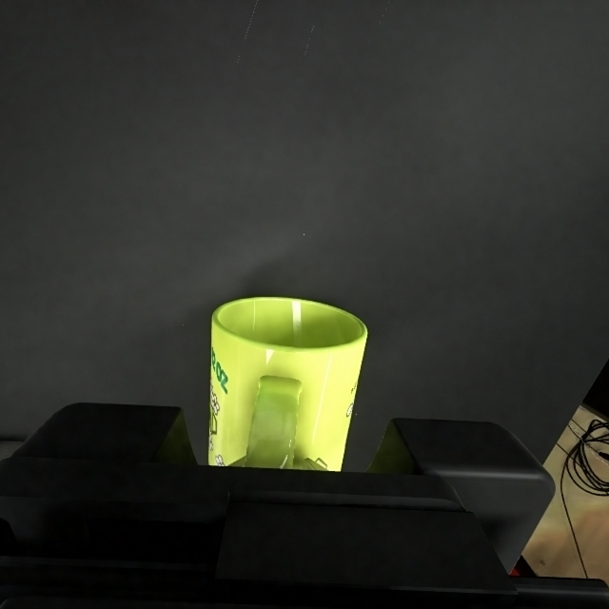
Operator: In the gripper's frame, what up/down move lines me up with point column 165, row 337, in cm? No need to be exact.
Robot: Shift 3 centimetres up.
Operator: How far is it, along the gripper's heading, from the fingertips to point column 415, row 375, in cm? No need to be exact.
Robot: 9 centimetres.
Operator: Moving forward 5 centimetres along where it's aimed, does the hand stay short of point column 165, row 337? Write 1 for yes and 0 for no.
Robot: 1
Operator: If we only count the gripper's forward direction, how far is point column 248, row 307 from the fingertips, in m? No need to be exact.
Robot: 0.07 metres.
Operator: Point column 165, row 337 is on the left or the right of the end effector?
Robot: Left.
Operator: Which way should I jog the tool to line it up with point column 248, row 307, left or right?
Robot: Left.
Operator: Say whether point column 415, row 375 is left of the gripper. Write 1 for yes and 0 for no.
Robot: 0
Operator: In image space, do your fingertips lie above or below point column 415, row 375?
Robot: The fingertips appear below point column 415, row 375 in the photo.
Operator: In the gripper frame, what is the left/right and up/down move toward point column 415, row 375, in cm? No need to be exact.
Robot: 10 centimetres right / 1 centimetre down.
